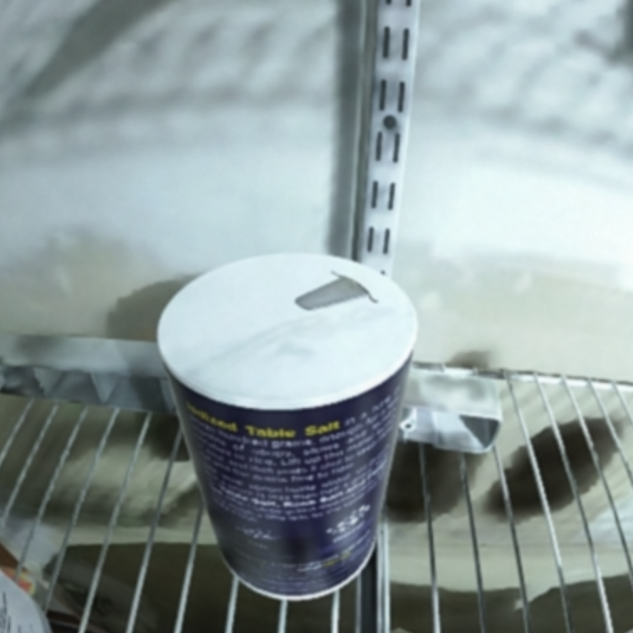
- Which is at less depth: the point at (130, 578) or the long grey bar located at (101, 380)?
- The long grey bar located at (101, 380)
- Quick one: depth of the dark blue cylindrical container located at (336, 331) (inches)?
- 5.9 in
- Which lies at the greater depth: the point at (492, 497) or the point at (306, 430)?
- The point at (492, 497)
